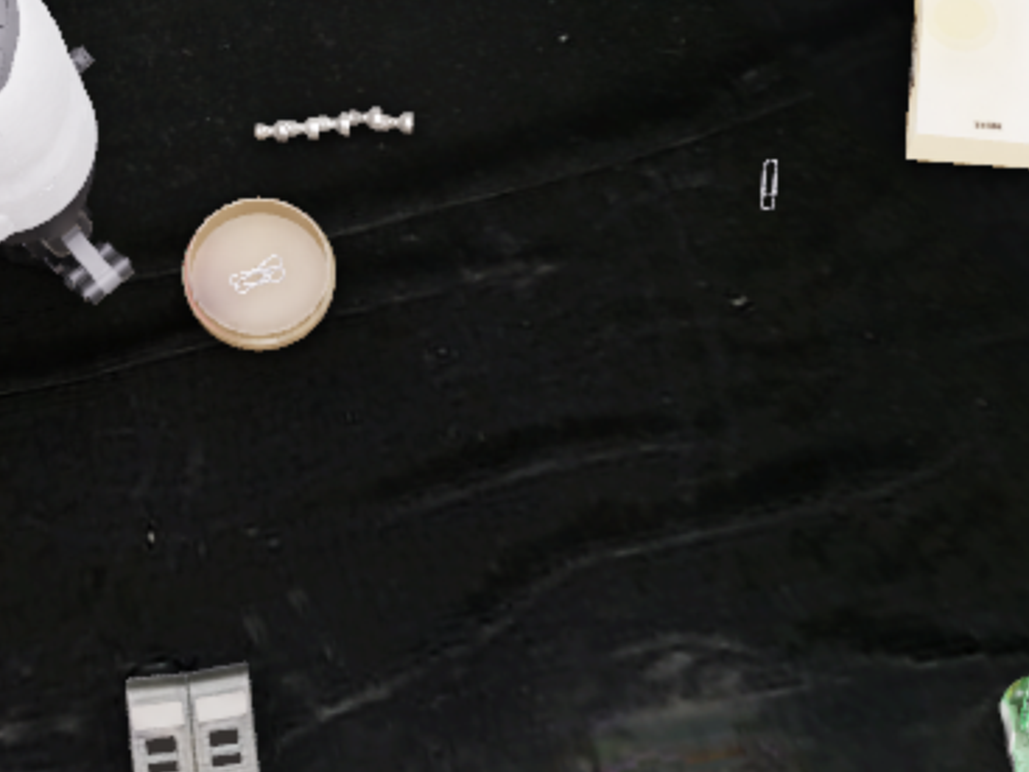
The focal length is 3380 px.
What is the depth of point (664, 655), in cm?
167.9
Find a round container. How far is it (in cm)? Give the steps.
Pixel: (308, 258)
Edges: (205, 221), (312, 328)
Size in the image = sqrt((312 - 205)^2 + (328 - 221)^2) = 151 px
Real size ≈ 7.7 cm
Depth = focal length * real size / size in the image = 3380 * 7.7 / 151 = 172.4 cm
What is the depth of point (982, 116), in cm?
173.5
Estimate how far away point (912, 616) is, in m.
1.694
